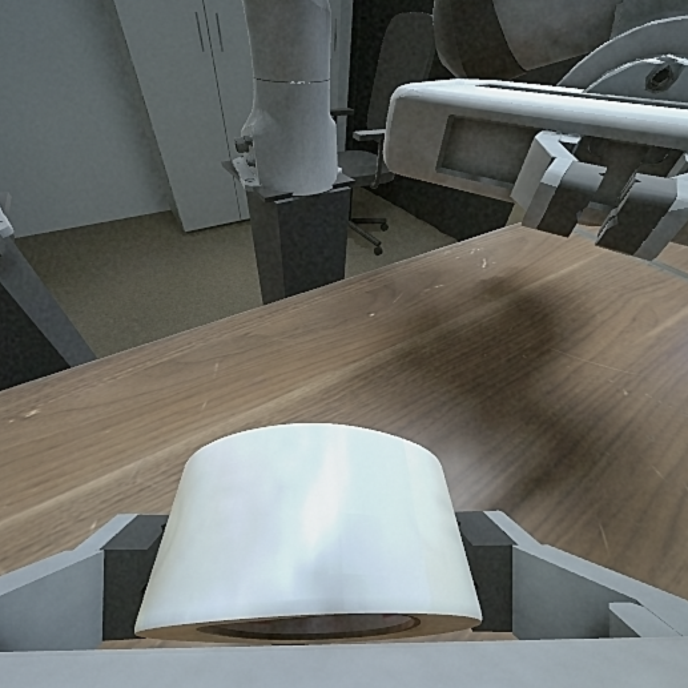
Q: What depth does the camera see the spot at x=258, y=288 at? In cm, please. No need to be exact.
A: Roughly 180 cm.
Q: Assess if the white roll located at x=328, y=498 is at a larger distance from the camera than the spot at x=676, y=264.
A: No.
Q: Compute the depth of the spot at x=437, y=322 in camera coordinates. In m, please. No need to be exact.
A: 0.31 m.
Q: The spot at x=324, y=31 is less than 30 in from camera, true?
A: Yes.
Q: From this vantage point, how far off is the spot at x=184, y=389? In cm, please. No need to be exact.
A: Estimated at 24 cm.
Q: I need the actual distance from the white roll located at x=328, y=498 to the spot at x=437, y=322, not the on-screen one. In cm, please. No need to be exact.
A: About 28 cm.
